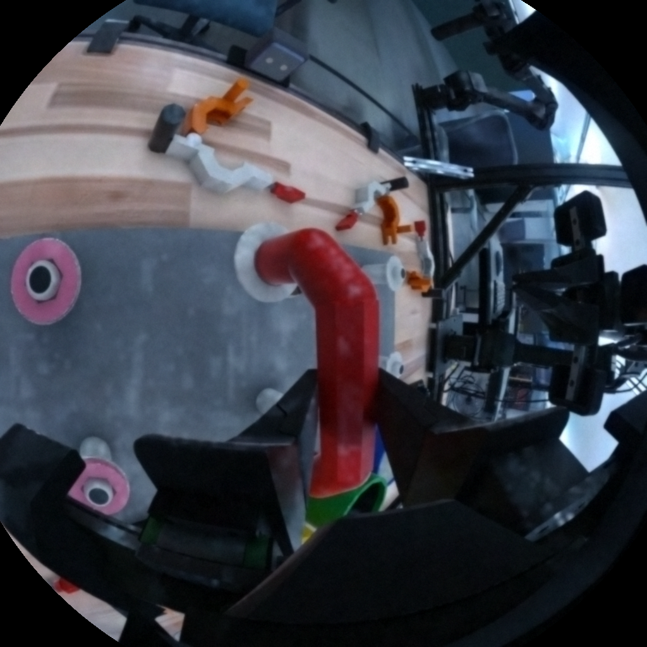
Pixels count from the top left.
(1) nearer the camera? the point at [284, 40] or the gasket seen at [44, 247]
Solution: The gasket seen at [44, 247]
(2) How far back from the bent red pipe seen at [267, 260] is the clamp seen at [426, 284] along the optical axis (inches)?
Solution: 12 in
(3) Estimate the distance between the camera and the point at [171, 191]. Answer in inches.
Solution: 6 in
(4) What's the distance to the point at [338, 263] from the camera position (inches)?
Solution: 3 in
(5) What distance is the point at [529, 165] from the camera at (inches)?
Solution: 13 in
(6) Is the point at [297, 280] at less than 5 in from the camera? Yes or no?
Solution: Yes
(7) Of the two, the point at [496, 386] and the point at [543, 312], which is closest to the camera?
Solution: The point at [543, 312]
